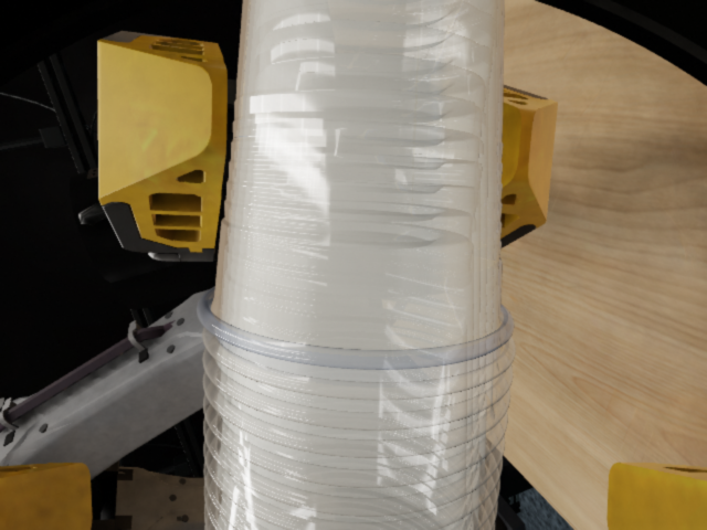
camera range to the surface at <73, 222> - 127 centimeters.
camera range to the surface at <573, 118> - 23 centimeters.
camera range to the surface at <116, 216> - 11 centimeters.
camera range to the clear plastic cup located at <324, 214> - 8 centimeters.
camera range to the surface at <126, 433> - 29 centimeters.
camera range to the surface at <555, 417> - 32 centimeters.
